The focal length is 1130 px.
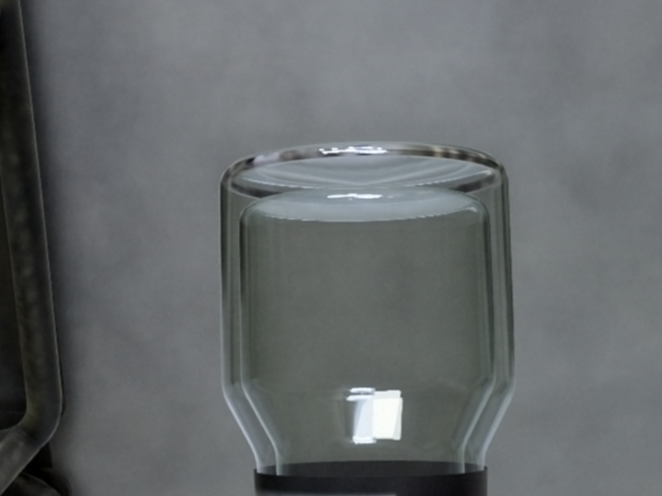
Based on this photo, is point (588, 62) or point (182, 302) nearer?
point (588, 62)

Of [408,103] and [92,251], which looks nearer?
[408,103]

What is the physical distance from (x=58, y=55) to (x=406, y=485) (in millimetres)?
121

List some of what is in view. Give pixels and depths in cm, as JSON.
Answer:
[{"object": "clear grinder", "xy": [335, 377], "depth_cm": 15.7}]

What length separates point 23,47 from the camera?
0.224m

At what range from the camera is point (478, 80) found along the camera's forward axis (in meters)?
0.223

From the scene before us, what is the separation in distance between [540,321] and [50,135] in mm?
111

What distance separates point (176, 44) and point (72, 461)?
0.355 ft

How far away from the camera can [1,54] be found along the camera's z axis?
0.221 meters

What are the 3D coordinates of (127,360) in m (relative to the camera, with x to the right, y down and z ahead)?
(-0.047, 0.026, 0.259)

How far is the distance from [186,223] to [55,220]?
3.0cm

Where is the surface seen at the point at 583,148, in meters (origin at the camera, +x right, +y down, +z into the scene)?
(0.050, -0.020, 0.227)

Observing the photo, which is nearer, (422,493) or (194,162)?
(422,493)

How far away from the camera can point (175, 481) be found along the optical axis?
27.2 cm

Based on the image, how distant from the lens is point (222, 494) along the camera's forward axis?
0.893 ft

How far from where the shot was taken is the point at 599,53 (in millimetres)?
219

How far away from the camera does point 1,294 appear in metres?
0.262

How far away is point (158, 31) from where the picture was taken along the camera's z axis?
22.5 cm
